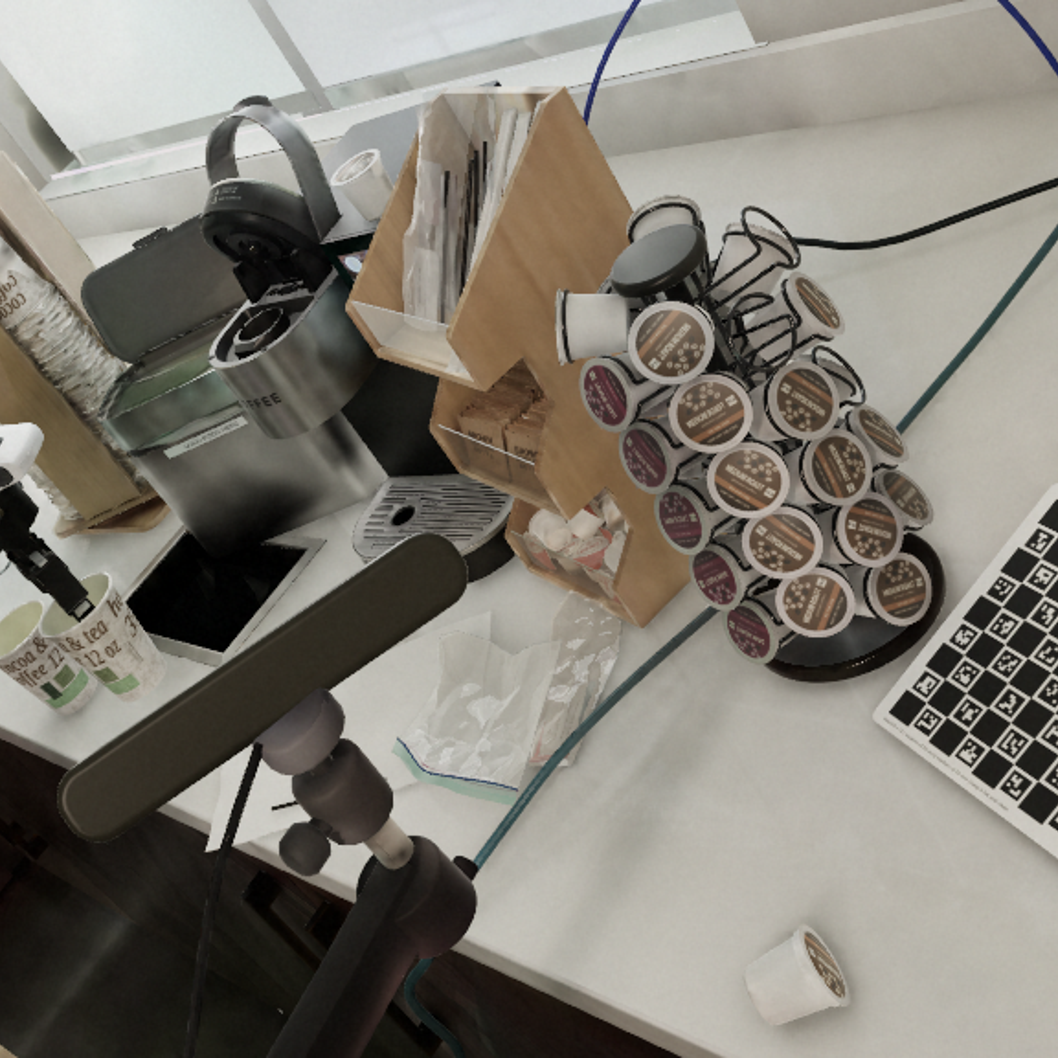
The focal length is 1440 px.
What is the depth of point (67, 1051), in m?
2.575
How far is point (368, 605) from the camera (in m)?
0.526
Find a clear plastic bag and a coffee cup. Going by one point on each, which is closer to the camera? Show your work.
Clear plastic bag: at (483, 731), depth ≈ 116.5 cm
Coffee cup: at (120, 664), depth ≈ 141.7 cm
Compare the depths: 116.5 < 141.7
Answer: clear plastic bag
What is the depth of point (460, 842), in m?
1.125
